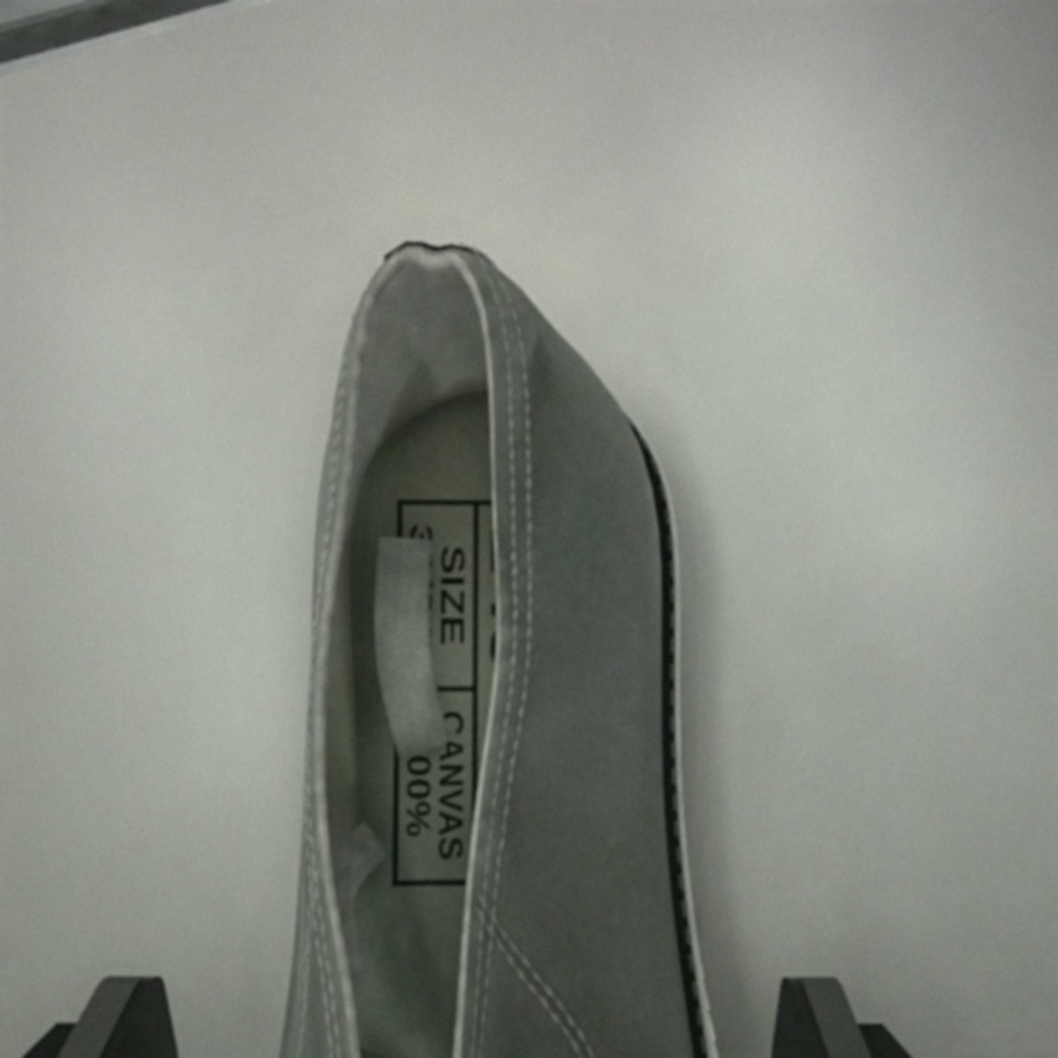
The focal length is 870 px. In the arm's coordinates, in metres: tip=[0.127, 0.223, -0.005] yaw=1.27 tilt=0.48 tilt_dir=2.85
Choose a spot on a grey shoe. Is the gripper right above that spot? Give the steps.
Grey shoe: pixel (484, 628)
Where the gripper would land: (485, 925)
Offset right in the image ≈ 0.000 m
Offset up in the image ≈ 0.052 m
Image right, in the arm's axes = (cos(yaw), sin(yaw)) = (cos(1.27), sin(1.27)) = (0.296, 0.955)
Image up, in the arm's axes = (-sin(yaw), cos(yaw)) = (-0.955, 0.296)
Move = offset right · image right + offset up · image up = 0.000 · (0.296, 0.955) + 0.052 · (-0.955, 0.296) = (-0.050, 0.015) m
Goal = tip + move = (0.127, 0.223) + (-0.050, 0.015) = (0.077, 0.238) m
Distance to move = √((-0.050)² + 0.015²) = 0.052 m
Lined up (within 0.02 m)? 0.052 ≥ 0.02, so no
